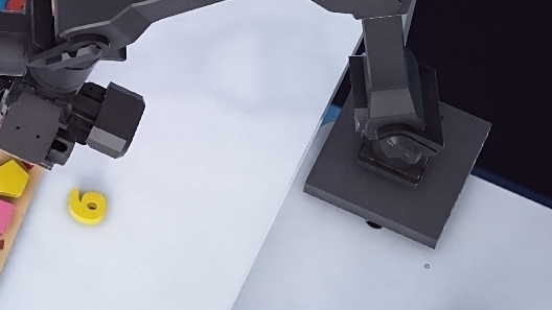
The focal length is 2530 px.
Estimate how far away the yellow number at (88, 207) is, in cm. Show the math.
Actual size ≈ 3.6 cm
Edges: (69, 204), (106, 210)
Size in pixels = √((106 - 69)² + (210 - 204)²) = 37 px
Depth = focal length × actual size / size in pixels = 2530 × 3.6 / 37 = 246.2 cm
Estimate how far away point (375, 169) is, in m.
2.462
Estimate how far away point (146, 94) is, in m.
2.476
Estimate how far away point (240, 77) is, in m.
2.486
